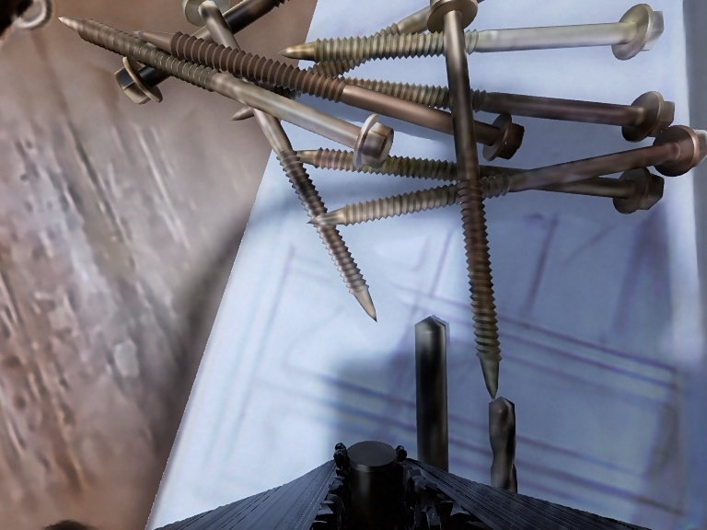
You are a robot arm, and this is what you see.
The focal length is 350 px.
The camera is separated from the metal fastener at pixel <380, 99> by 8.8 centimeters.
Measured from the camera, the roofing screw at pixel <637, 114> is 9.1 centimeters away.
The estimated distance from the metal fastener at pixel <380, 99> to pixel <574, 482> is 11.9 centimeters.
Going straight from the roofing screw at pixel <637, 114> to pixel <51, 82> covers 16.7 centimeters.
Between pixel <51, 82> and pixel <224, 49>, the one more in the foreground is pixel <224, 49>.
